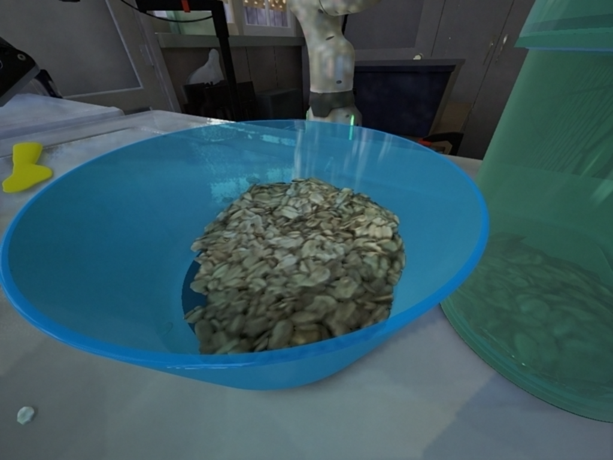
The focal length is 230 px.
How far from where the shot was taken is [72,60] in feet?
3.119

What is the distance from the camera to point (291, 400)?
0.208ft

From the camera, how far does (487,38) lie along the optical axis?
3.710ft

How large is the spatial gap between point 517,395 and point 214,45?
1813 mm

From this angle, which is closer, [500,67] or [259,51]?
[500,67]

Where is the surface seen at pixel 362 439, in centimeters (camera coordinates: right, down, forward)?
(1.4, 5.3, 5.7)

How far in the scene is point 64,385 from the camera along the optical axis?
0.218 feet

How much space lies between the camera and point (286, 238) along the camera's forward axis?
0.100 m

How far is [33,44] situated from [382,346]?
1516 millimetres

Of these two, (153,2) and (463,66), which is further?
(463,66)

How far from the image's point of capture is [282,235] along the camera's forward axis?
102 mm

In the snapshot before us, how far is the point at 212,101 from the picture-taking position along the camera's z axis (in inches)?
51.02

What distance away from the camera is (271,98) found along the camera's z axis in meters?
1.567

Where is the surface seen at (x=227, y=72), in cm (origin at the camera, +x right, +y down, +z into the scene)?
(-26.7, -53.2, 76.3)

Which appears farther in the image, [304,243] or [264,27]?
[264,27]

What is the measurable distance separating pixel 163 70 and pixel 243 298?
62.79 inches

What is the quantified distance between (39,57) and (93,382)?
1.458 meters
